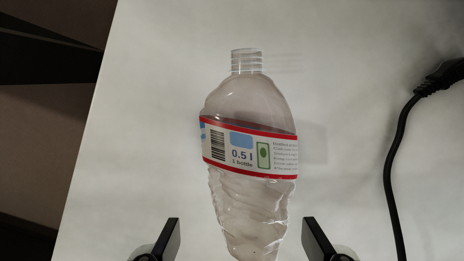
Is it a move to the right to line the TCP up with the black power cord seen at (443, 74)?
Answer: Yes
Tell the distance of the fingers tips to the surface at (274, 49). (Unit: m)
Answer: The fingertips are 0.147 m from the surface at (274, 49).
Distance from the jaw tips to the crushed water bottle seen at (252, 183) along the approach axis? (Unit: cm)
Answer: I'd say 1.3 cm.
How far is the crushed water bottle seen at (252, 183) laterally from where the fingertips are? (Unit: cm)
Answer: It's 1.0 cm right.
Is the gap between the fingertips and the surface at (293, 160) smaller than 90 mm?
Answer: Yes
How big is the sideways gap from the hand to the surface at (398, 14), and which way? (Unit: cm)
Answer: Around 13.9 cm right.
